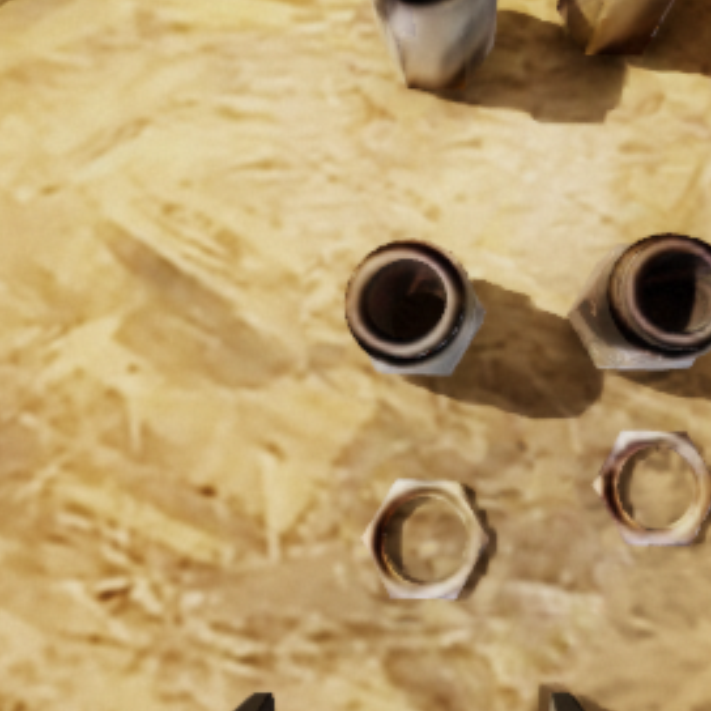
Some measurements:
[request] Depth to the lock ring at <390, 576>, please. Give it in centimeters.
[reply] 16.1 centimeters or so.
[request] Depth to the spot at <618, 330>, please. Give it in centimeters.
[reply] 12.3 centimeters or so.
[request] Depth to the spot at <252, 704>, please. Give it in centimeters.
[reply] 10.2 centimeters or so.
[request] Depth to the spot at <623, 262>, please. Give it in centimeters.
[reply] 12.2 centimeters or so.
